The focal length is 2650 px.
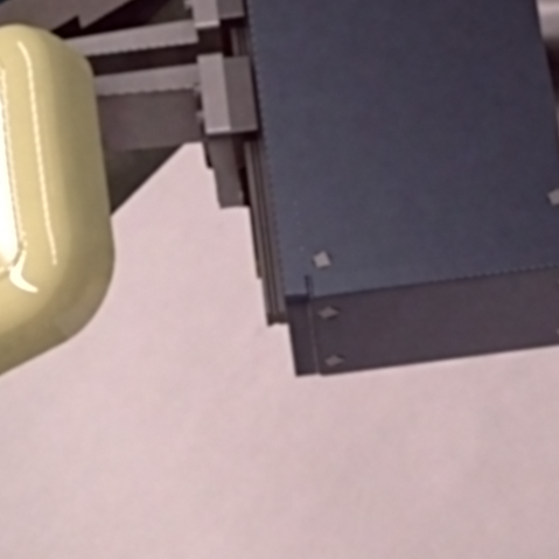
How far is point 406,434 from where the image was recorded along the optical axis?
1.04 m

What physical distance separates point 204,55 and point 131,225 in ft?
1.72

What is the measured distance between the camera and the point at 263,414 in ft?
3.60

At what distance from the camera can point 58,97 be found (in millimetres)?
644

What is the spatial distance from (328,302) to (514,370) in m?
0.40

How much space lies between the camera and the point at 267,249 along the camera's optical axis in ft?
2.14

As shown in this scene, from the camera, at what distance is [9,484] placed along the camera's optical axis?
46.15 inches

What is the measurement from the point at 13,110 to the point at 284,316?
0.271ft

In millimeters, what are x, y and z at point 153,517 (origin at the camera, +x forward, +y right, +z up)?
(1110, -52, -99)

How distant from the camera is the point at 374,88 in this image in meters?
0.66

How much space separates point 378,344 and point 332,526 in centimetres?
39.5

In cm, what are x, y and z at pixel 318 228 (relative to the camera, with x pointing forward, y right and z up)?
(64.6, 0.9, 1.3)

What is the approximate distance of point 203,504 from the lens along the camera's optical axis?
1096mm

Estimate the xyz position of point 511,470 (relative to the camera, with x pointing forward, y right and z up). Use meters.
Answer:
(1.005, 0.088, -0.073)

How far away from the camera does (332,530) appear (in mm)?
1047

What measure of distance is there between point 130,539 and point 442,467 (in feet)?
0.51

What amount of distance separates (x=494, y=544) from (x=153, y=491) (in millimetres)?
180

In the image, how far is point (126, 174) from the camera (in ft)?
7.34
